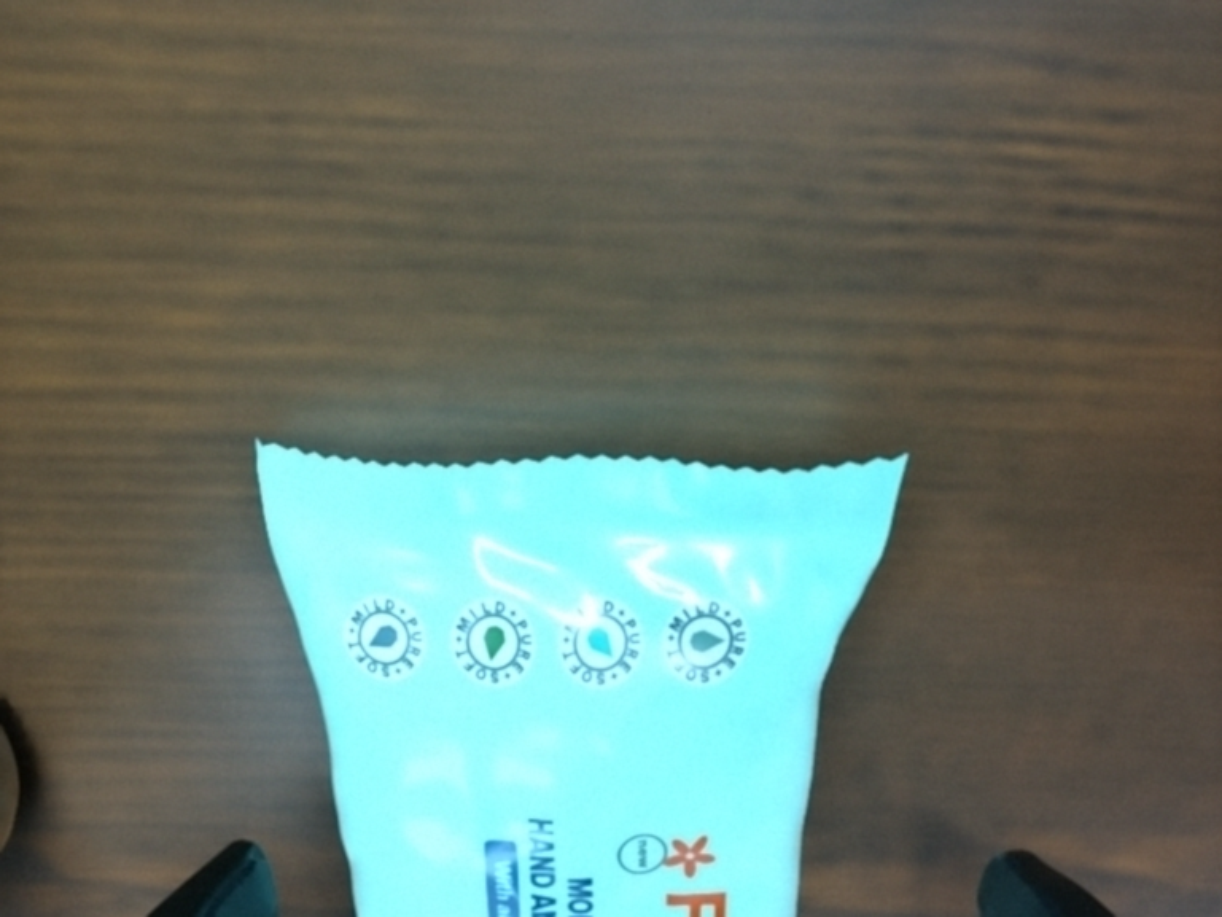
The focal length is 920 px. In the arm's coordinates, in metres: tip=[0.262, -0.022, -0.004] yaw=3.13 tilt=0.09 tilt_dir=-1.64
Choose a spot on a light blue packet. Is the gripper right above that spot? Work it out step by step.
Light blue packet: pixel (579, 636)
Going straight down, the gripper lands at: (617, 810)
Gap right in the image ≈ -0.005 m
Gap up in the image ≈ 0.025 m
Image right, in the arm's axes = (cos(yaw), sin(yaw)) = (cos(3.13), sin(3.13)) = (-1.000, 0.012)
Image up, in the arm's axes = (-sin(yaw), cos(yaw)) = (-0.012, -1.000)
Move = gap right * image right + gap up * image up = -0.005 * (-1.000, 0.012) + 0.025 * (-0.012, -1.000) = (0.005, -0.025) m
New position = tip + move = (0.262, -0.022) + (0.005, -0.025) = (0.267, -0.047) m
Length of the move = sqrt(0.005^2 + (-0.025)^2) = 0.025 m
Lined up (within 0.02 m)? 0.025 >= 0.02, so no
